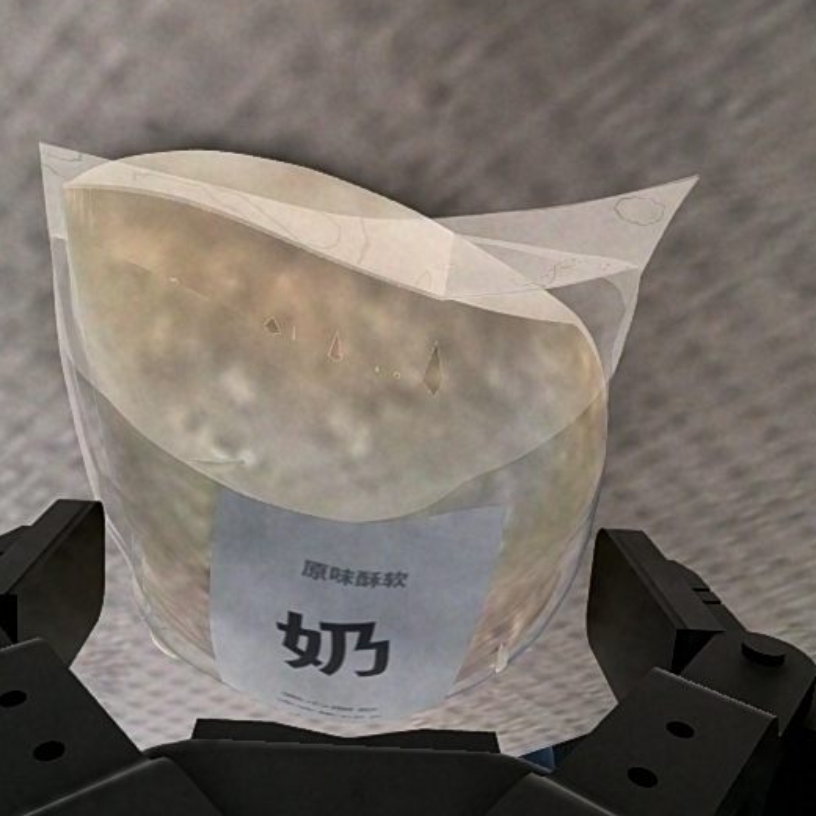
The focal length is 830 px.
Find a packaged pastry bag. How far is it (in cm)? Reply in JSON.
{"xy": [278, 444], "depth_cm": 11.5}
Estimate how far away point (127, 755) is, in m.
0.07
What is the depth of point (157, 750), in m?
0.08
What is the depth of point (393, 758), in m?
0.08
